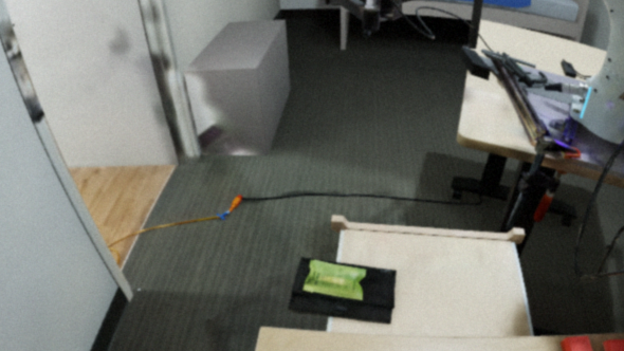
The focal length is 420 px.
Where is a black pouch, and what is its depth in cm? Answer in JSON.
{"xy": [378, 312], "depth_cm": 65.3}
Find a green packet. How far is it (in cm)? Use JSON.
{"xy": [342, 284], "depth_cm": 67.6}
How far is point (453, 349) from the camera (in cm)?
52.7
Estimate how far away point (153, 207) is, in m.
1.914
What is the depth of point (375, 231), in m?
0.788
